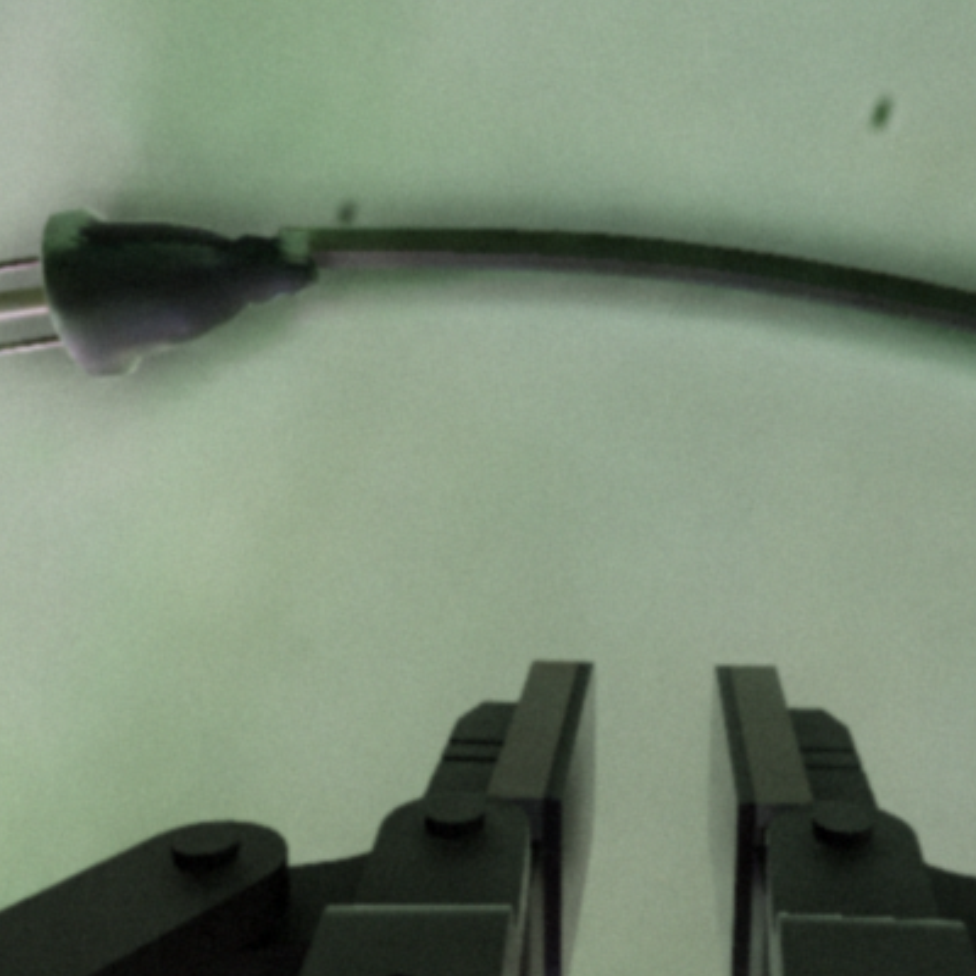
**The black power cord seen at (140, 291) closer than 0.07 meters to the fingertips?**
no

**What's the z-distance of the surface at (176, 64) from the camera? (Unit: metres) Digits only.**
0.227

**you're the gripper. is the surface at (369, 262) less than 0.3 meters from your fingertips?**
yes

**Distance and direction, both horizontal and vertical, from the gripper's aim to the surface at (176, 64)? (Unit: metres) Digits only. Count right and up as positive.**
-0.079, 0.079

